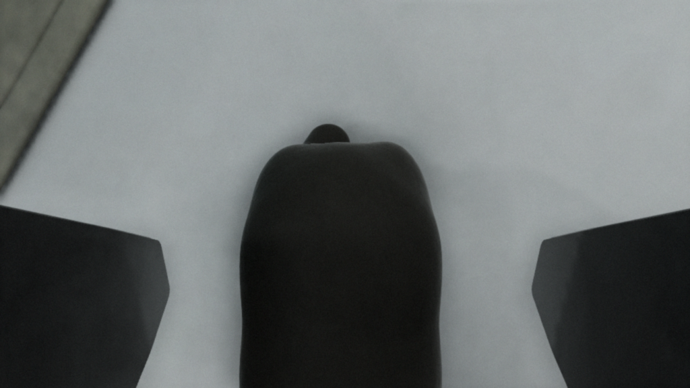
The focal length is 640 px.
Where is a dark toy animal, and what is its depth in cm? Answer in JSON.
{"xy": [322, 225], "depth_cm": 9.3}
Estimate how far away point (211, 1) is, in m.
0.139
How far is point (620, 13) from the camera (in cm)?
13.9
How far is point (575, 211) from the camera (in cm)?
13.5
